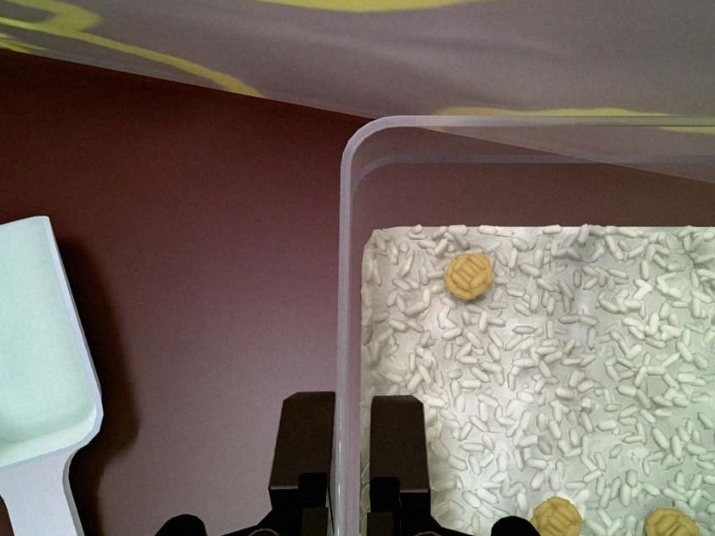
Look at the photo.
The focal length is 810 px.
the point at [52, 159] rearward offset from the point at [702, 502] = 15.7 cm
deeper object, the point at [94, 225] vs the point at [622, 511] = The point at [94, 225]
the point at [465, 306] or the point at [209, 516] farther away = The point at [209, 516]
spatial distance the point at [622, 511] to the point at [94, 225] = 21.9 cm
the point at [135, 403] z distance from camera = 28.1 cm
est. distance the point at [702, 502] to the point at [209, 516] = 16.3 cm
